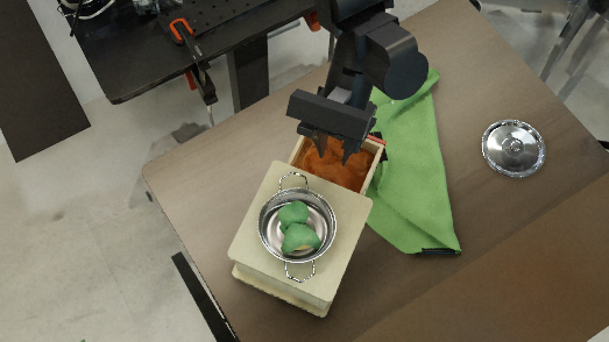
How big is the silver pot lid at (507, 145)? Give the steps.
True size ≈ 9.6 cm
Opposite edges: (484, 133), (542, 163)
Size in pixels = √((542 − 484)² + (163 − 133)²) = 65 px
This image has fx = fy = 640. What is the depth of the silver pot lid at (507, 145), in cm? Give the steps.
Distance = focal length × true size / size in pixels = 640 × 9.6 / 65 = 94.5 cm
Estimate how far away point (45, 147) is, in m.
1.794
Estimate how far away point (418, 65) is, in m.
0.679
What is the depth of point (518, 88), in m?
1.027
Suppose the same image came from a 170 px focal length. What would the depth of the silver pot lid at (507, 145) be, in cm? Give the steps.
Distance = focal length × true size / size in pixels = 170 × 9.6 / 65 = 25.1 cm
